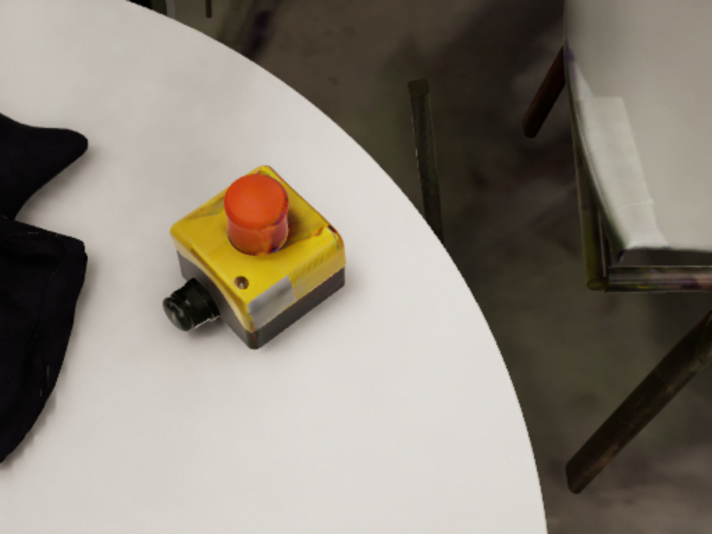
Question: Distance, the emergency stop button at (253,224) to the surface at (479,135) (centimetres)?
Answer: 108

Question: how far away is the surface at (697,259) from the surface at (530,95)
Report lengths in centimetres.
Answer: 32

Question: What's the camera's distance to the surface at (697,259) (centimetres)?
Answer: 176

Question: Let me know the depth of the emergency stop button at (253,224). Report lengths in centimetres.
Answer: 80

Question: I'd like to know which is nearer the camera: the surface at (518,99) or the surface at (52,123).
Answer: surface at (52,123)

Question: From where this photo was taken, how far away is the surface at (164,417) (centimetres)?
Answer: 84

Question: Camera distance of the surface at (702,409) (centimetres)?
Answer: 165

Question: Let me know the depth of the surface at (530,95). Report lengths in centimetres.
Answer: 188

